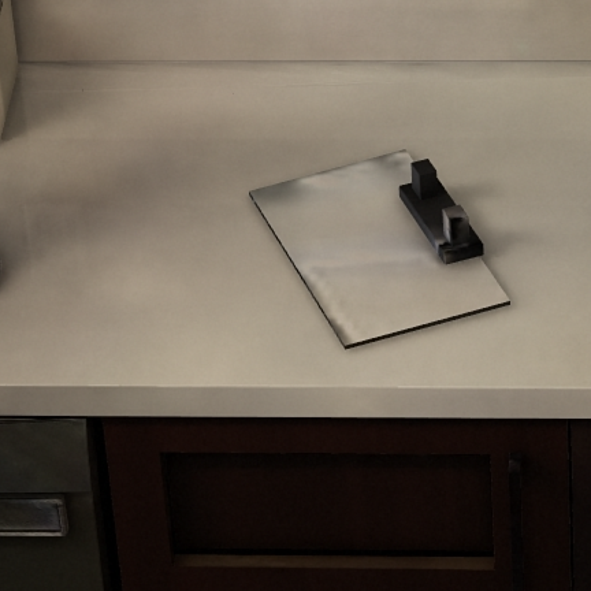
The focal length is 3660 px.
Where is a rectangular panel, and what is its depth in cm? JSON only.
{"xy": [406, 226], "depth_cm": 384.3}
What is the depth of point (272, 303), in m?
3.755
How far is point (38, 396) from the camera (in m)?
3.668
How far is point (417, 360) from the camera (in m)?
3.667
